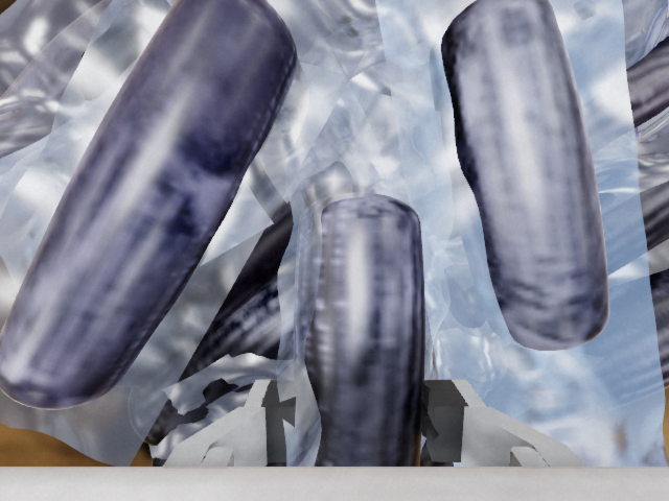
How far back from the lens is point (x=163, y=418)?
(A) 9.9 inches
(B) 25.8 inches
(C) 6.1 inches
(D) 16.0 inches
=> (C) 6.1 inches
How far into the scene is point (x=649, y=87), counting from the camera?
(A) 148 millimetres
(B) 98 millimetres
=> (A) 148 millimetres
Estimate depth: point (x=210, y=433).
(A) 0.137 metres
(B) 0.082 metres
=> (B) 0.082 metres
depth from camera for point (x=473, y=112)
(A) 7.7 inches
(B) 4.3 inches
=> (B) 4.3 inches
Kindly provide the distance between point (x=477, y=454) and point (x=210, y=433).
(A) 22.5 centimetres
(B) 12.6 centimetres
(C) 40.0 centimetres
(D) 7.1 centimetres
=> (D) 7.1 centimetres
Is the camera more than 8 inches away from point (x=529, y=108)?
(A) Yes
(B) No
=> (B) No
